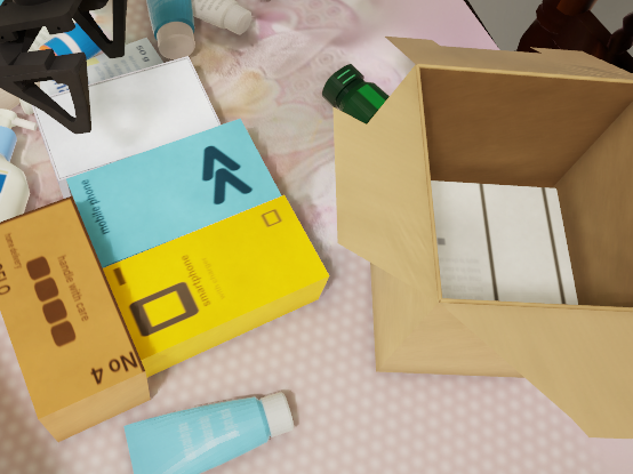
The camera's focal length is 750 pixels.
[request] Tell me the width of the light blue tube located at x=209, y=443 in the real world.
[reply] 49 mm
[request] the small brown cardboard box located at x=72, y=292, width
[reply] 80 mm
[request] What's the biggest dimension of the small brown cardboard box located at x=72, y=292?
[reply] 178 mm
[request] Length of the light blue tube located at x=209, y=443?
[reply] 133 mm
